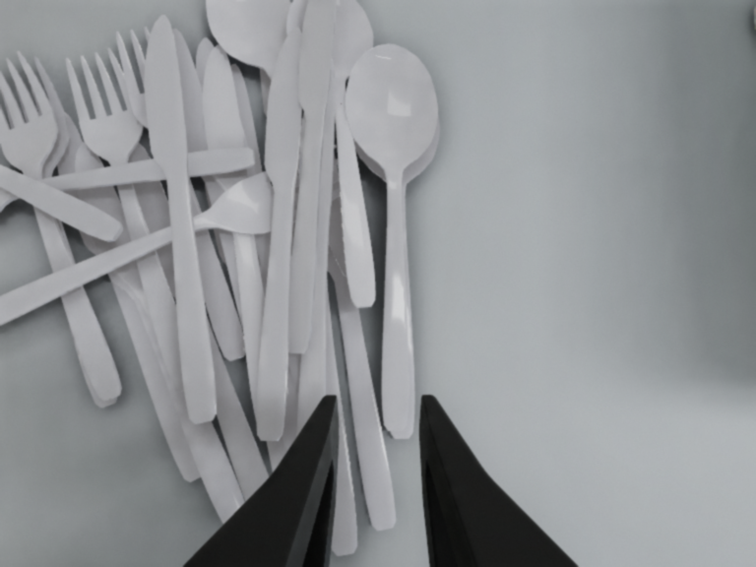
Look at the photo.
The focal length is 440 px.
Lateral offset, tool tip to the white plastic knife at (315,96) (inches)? Roughly 1.0 in left for the white plastic knife at (315,96).
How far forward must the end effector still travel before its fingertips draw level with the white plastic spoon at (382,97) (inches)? I'd say 4.4 in.
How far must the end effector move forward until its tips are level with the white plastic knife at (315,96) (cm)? 10.5 cm forward.
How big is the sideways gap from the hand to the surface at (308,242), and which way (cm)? Maybe 2.6 cm left.
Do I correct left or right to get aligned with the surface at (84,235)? Left for the surface at (84,235).
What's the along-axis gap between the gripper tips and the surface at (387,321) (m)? The surface at (387,321) is 0.048 m ahead.
